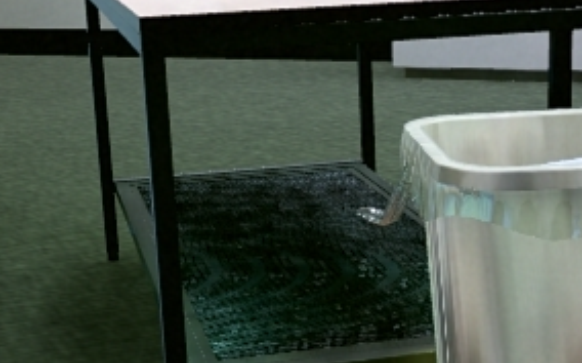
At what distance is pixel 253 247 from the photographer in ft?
5.164

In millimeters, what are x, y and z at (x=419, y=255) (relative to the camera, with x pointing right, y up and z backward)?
(157, -90, -1507)

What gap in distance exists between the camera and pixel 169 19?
3.493ft

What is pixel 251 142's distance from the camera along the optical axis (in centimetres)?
294.0

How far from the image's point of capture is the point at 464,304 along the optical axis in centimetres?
91.5

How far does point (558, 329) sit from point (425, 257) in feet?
1.962

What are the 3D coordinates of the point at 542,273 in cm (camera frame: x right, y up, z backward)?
(18.1, -6.7, -88.8)

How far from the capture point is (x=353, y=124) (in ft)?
10.273

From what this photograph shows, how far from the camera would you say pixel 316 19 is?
1.094 metres

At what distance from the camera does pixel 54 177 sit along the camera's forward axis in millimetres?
2638

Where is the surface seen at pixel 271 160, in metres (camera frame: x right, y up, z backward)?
(-0.043, 0.045, -2.719)

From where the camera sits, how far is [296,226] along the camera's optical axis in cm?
166.7

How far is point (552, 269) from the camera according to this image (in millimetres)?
888
